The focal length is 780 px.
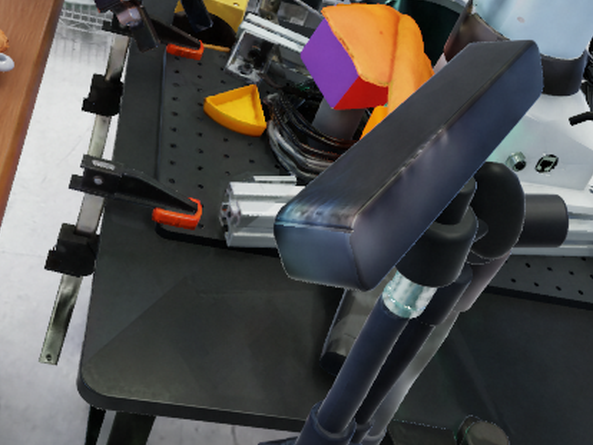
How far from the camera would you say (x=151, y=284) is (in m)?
0.607

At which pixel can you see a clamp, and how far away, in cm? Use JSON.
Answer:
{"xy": [162, 199], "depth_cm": 64.1}

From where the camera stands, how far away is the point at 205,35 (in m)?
0.891

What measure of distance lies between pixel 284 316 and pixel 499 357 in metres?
0.194

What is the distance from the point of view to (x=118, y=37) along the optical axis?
826mm

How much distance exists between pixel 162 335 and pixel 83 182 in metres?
0.141

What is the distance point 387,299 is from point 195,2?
0.494 meters

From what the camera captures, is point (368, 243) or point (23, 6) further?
point (23, 6)

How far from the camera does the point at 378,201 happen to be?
0.262 m

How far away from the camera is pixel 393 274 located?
24.55 inches

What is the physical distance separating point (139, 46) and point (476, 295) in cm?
41.2

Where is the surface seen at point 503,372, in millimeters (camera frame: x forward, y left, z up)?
(666, -174, -126)

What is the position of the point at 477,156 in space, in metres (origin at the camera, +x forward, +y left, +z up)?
(0.319, -0.074, 0.027)

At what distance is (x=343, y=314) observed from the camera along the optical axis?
595 mm

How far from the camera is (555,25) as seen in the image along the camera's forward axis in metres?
0.651

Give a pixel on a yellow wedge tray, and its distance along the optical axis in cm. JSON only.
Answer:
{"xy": [235, 112], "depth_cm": 78.6}

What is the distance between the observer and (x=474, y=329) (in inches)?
27.27

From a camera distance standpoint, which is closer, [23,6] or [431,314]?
[431,314]

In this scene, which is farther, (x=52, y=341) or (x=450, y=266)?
(x=52, y=341)
